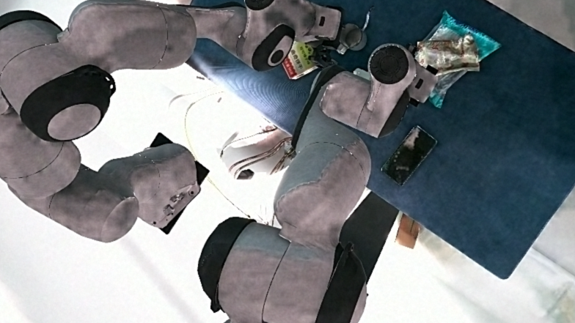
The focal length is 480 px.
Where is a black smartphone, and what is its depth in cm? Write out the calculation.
Pixel: (416, 138)
Opposite edges: (390, 178), (427, 133)
Apparent size = √((427 - 390)² + (178 - 133)²) = 58 px
Physical size ≈ 16.1 cm
Distance = focal length · physical size / apparent size = 480 · 16.1 / 58 = 133.2 cm
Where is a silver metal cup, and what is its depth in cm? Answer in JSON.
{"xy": [356, 40], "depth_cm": 135.6}
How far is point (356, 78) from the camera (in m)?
0.904
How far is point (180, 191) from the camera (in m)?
1.182
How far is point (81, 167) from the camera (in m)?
0.910
